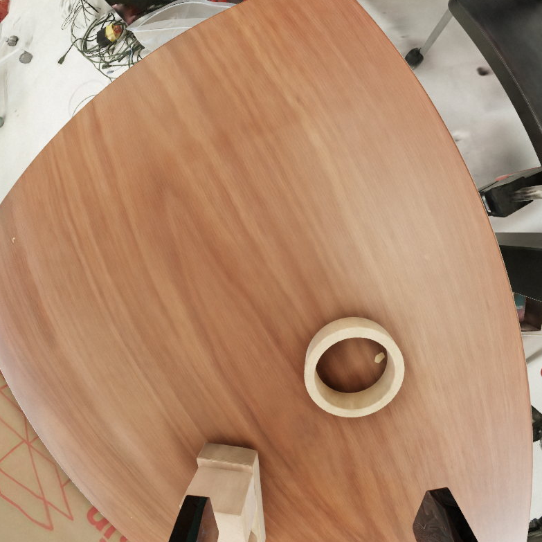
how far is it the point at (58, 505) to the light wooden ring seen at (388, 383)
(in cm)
The light wooden ring seen at (388, 383) lies at a distance from the point at (58, 505) of about 28.4 centimeters.

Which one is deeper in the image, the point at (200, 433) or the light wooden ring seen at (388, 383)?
Of the light wooden ring seen at (388, 383) and the point at (200, 433), the camera is farther from the point at (200, 433).

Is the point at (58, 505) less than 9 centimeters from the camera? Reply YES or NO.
NO

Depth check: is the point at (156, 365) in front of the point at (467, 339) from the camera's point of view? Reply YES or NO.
NO

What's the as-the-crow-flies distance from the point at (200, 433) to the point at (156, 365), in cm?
From the point at (200, 433) to the point at (156, 365) it is 4.4 centimeters.

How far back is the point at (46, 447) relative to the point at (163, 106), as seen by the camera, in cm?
With the point at (163, 106) set to zero depth, the point at (46, 447) sits at 5.6 centimeters.

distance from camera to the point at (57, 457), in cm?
The picture puts the point at (57, 457) at a depth of 17.0 centimeters.

